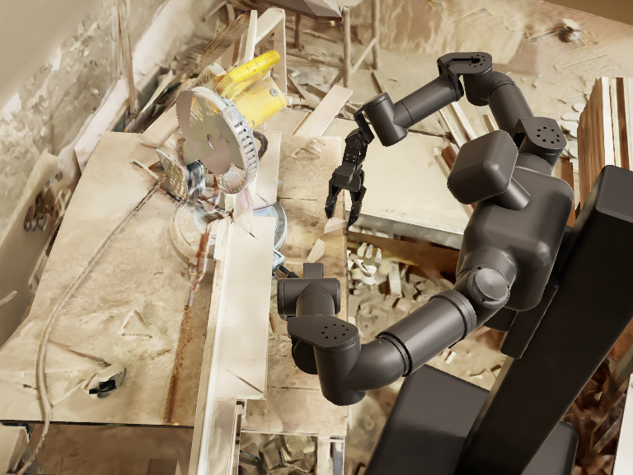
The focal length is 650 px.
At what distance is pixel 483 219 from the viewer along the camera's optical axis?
1.266 m

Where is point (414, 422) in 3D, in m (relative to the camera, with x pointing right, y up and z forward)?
(0.322, -0.605, 2.136)

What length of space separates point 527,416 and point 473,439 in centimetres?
24.4

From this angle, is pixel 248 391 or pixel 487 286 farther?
pixel 248 391

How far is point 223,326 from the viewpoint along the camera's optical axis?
1.575 m

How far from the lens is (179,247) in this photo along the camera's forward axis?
1.776 m

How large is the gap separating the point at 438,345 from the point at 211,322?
59.9 centimetres

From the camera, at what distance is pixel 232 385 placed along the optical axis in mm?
1470

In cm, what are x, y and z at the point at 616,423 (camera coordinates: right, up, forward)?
(96.8, -60.1, 211.1)

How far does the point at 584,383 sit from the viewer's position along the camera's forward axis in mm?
1469

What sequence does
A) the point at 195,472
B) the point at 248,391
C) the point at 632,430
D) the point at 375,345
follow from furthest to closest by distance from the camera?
the point at 632,430 > the point at 248,391 > the point at 195,472 > the point at 375,345

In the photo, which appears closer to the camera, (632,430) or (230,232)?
(230,232)

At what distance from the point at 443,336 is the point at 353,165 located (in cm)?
70.0

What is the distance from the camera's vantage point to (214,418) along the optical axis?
4.642ft

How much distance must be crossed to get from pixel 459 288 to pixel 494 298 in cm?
6.7

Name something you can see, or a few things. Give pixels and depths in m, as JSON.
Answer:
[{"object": "beige wooden fence", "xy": [238, 296], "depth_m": 1.637}, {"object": "beige power cord", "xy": [42, 435], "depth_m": 1.440}]

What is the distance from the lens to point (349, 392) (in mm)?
1056

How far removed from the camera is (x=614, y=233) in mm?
1162
